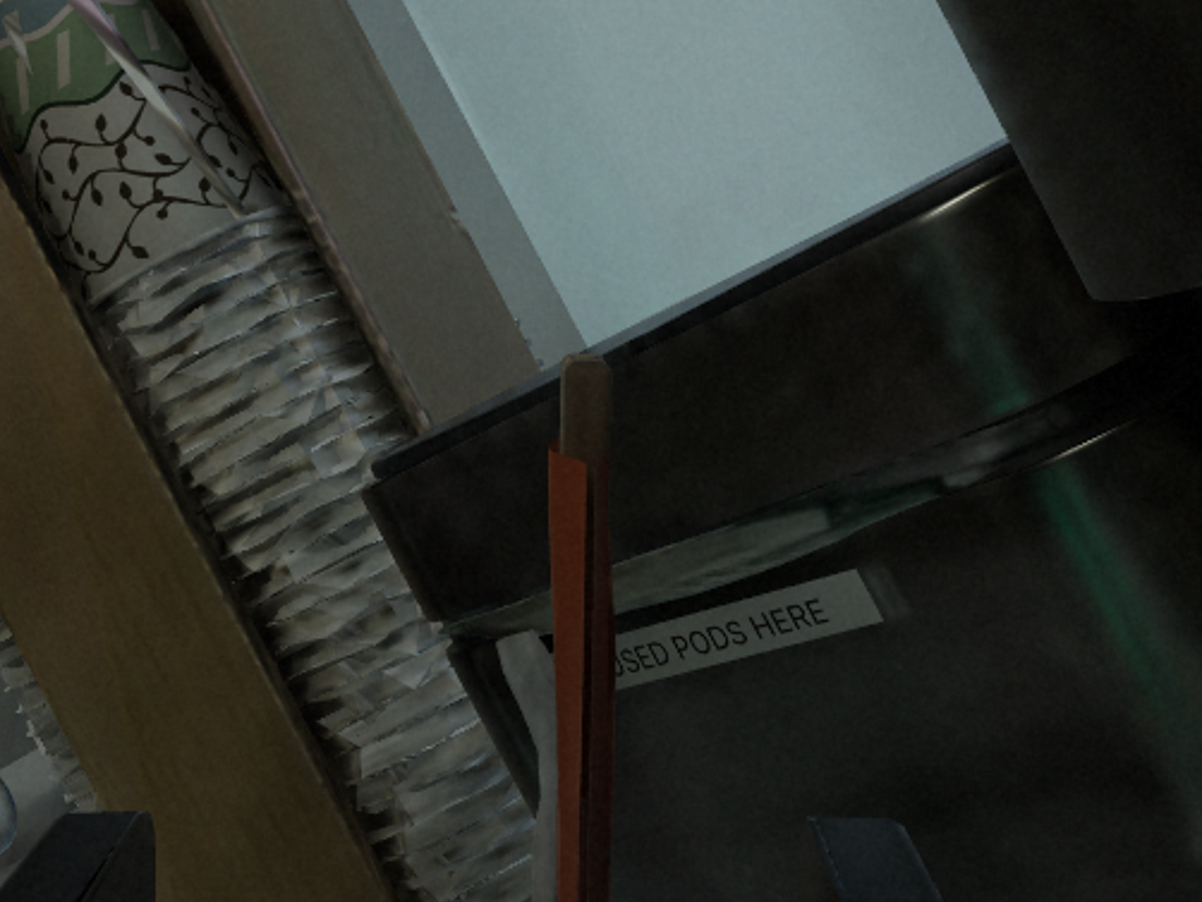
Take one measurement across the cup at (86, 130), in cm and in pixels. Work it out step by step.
Real size ≈ 7.0 cm
Opposite edges: (19, 165), (200, 74)
Apparent size = √((200 − 19)² + (165 − 74)²) = 203 px
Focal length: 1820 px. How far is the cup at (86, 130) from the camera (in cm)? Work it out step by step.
Depth = focal length × real size / apparent size = 1820 × 7.0 / 203 = 62.8 cm
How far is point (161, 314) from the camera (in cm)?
60.6
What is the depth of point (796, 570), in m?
0.357
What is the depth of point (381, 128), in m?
0.688
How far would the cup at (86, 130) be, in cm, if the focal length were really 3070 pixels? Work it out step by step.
Depth = focal length × real size / apparent size = 3070 × 7.0 / 203 = 105.9 cm
